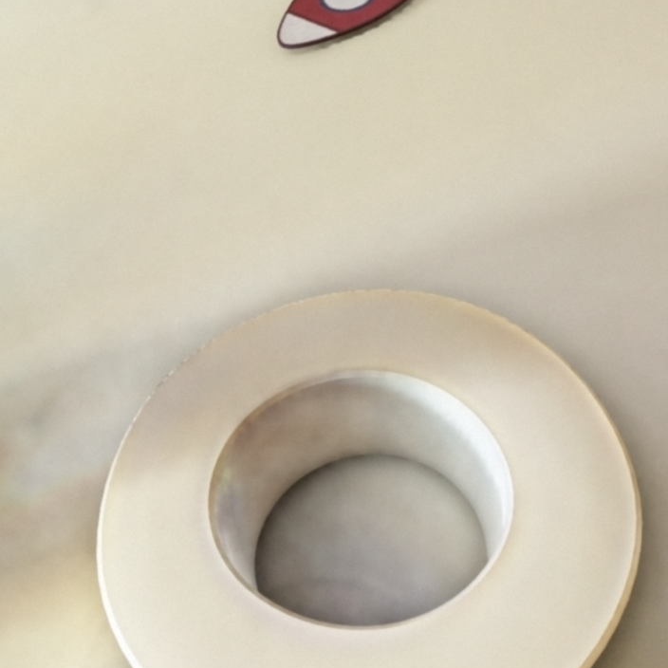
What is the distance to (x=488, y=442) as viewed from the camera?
101 millimetres

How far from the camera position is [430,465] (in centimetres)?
12.4

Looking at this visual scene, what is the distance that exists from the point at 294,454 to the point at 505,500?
36 mm

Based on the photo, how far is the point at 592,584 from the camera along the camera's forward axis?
88 mm

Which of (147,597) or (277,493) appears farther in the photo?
(277,493)

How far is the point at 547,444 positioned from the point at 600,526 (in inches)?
0.49

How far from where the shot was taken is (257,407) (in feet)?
0.352

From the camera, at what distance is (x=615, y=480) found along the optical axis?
0.095 metres

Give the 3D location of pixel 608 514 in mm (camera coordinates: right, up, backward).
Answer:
(34, -22, -93)

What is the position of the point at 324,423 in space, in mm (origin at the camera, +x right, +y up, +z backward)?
(-1, -14, -118)

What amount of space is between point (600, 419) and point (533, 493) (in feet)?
0.047

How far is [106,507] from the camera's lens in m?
0.101

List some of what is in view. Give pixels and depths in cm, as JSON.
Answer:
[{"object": "tape roll", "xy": [557, 513], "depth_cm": 9.3}]

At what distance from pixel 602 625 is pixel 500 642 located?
12 mm

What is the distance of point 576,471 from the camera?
97mm

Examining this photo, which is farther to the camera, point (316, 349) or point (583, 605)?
point (316, 349)

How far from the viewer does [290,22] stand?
0.660 feet
